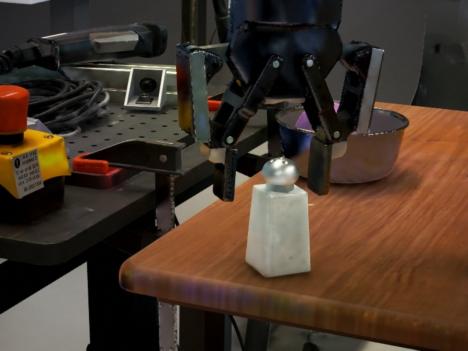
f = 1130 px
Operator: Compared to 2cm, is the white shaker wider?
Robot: yes
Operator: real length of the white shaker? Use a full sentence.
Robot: The true length of the white shaker, not its pixel size, is 8.0cm.
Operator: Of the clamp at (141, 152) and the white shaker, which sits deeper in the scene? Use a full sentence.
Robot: Of the clamp at (141, 152) and the white shaker, the more distant from the viewpoint is the clamp.
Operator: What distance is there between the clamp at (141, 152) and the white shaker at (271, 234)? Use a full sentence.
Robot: From the clamp at (141, 152) to the white shaker at (271, 234) it is 26.0cm.
